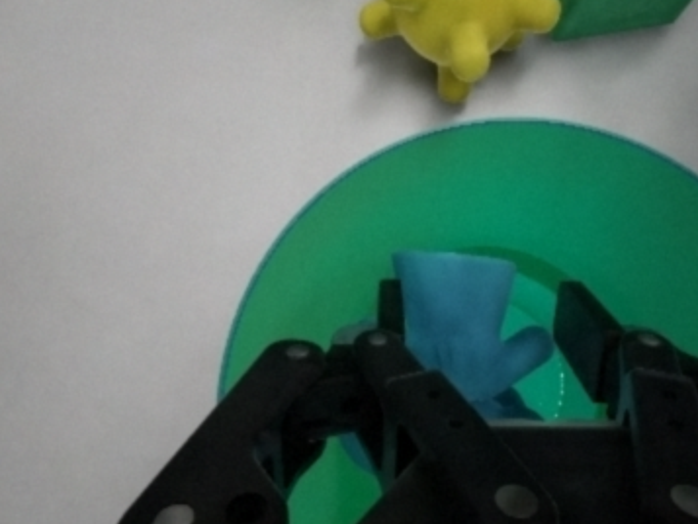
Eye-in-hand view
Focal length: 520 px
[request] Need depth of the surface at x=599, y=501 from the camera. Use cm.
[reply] approx. 7.9 cm
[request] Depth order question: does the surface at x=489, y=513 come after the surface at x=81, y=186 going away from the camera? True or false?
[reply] false
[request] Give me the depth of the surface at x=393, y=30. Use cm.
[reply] approx. 20.3 cm
